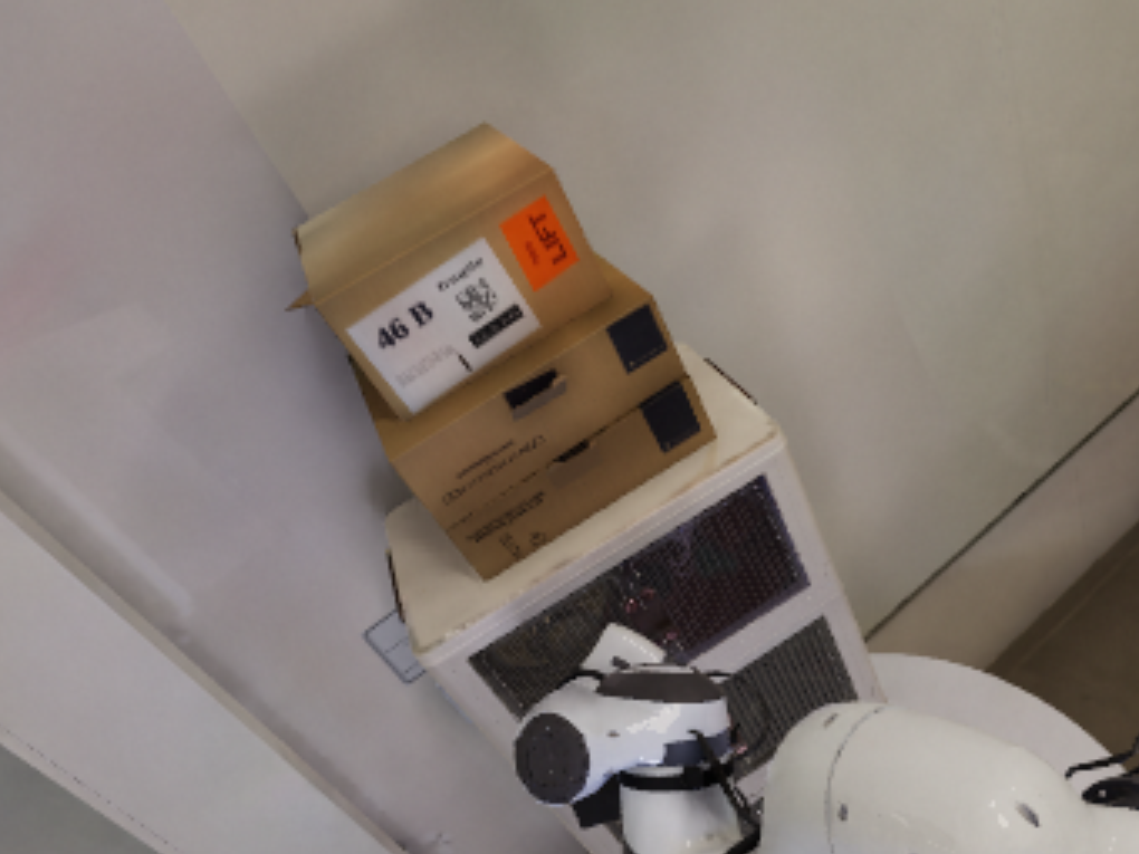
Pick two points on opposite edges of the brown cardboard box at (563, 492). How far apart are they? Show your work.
True size ≈ 31.0 cm
Endpoints: (465, 555), (703, 404)
Size in pixels = √((703 − 465)² + (555 − 404)²) = 282 px
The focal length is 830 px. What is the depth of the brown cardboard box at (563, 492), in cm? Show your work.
Distance = focal length × true size ÷ size in pixels = 830 × 31.0 ÷ 282 = 91.2 cm
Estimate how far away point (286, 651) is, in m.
1.155
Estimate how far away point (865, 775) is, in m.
0.459
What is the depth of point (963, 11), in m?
1.397
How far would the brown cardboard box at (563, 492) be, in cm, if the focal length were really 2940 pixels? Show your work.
Distance = focal length × true size ÷ size in pixels = 2940 × 31.0 ÷ 282 = 323.2 cm
